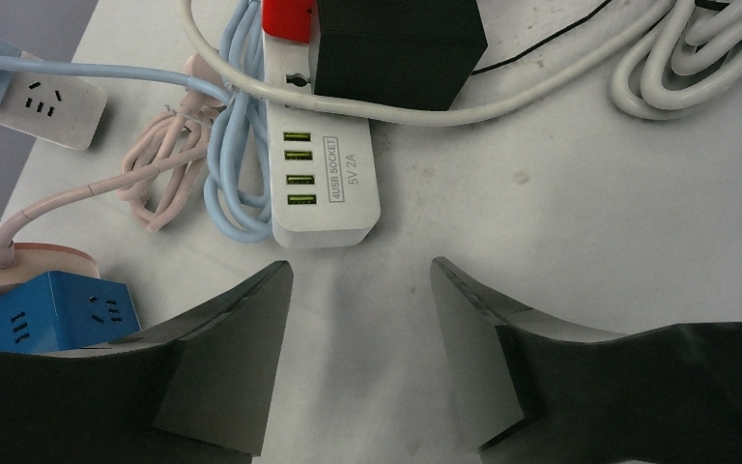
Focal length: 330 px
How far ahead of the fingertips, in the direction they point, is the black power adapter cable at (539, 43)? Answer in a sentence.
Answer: Counting only the direction the gripper points, the black power adapter cable at (539, 43) is ahead of the jaw tips by 9.5 cm.
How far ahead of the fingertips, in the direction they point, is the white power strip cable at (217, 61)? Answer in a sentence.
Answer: Counting only the direction the gripper points, the white power strip cable at (217, 61) is ahead of the jaw tips by 7.9 cm.
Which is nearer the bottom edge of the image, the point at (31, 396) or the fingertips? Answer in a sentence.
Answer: The point at (31, 396) is nearer the bottom of the image than the fingertips.
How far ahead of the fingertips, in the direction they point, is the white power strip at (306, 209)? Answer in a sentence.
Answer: Counting only the direction the gripper points, the white power strip at (306, 209) is ahead of the jaw tips by 1.9 cm.
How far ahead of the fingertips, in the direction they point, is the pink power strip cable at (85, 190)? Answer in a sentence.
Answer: Counting only the direction the gripper points, the pink power strip cable at (85, 190) is ahead of the jaw tips by 5.1 cm.
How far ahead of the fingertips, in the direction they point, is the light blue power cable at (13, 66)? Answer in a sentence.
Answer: Counting only the direction the gripper points, the light blue power cable at (13, 66) is ahead of the jaw tips by 10.8 cm.
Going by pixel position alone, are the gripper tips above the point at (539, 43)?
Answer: No.
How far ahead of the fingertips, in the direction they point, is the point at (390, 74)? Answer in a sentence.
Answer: Counting only the direction the gripper points, the point at (390, 74) is ahead of the jaw tips by 6.5 cm.
